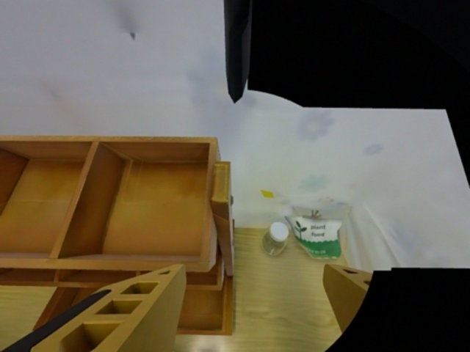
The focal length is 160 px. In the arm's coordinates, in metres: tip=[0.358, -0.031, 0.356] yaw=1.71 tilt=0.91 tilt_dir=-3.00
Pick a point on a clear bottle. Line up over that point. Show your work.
Clear bottle: pixel (272, 245)
Where the gripper would land: (240, 301)
Error right in the picture ≈ 0.083 m
Error up in the picture ≈ 0.112 m
Picture right, in the arm's axes = (cos(yaw), sin(yaw)) = (cos(1.71), sin(1.71)) = (-0.139, 0.990)
Picture up, in the arm's axes = (-sin(yaw), cos(yaw)) = (-0.990, -0.139)
Move = error right × picture right + error up × picture up = 0.083 × (-0.139, 0.990) + 0.112 × (-0.990, -0.139) = (-0.122, 0.067) m
New position = tip + move = (0.358, -0.031) + (-0.122, 0.067) = (0.236, 0.036) m
Distance to move = √((-0.122)² + 0.067²) = 0.139 m
Lined up before the move (within 0.02 m)? 0.139 ≥ 0.02, so no
